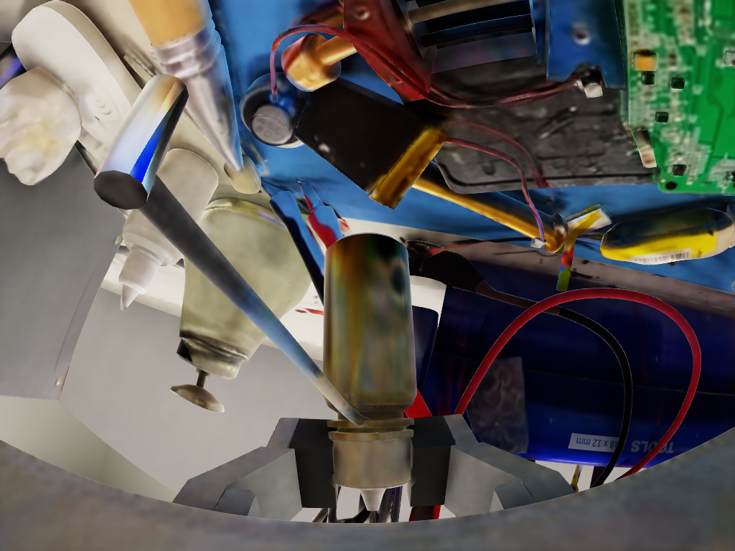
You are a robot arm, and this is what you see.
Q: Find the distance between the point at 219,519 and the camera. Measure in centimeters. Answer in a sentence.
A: In camera coordinates, the point at 219,519 has a depth of 3.5 cm.
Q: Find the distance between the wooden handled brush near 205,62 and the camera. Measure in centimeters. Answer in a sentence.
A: In camera coordinates, the wooden handled brush near 205,62 has a depth of 7.8 cm.
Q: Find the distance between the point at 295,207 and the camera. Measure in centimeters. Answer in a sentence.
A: In camera coordinates, the point at 295,207 has a depth of 15.6 cm.
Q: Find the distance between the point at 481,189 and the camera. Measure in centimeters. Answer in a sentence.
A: In camera coordinates, the point at 481,189 has a depth of 10.4 cm.
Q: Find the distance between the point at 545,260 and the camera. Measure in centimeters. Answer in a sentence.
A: In camera coordinates, the point at 545,260 has a depth of 15.9 cm.
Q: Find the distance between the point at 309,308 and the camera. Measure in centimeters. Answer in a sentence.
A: In camera coordinates, the point at 309,308 has a depth of 35.8 cm.
